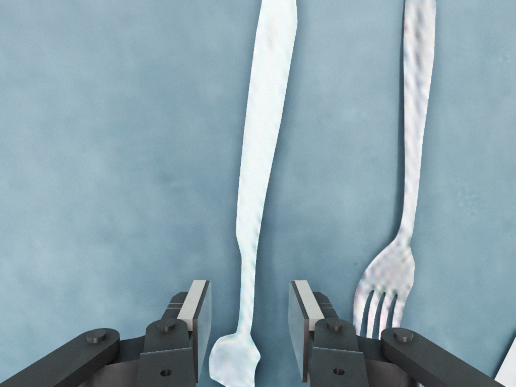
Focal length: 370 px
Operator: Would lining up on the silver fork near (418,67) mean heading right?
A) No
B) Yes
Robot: B
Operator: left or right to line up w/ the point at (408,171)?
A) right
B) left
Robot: A
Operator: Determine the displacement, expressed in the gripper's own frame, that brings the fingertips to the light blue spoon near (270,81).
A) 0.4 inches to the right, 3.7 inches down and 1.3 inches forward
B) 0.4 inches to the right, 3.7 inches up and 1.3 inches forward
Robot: B
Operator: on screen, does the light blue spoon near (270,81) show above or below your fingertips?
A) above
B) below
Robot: A
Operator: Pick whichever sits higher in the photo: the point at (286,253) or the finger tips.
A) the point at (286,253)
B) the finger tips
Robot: A
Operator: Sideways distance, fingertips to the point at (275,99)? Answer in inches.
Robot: 0.5 inches to the right
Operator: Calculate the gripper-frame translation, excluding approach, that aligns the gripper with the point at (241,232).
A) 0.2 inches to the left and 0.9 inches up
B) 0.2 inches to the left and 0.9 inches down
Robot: A
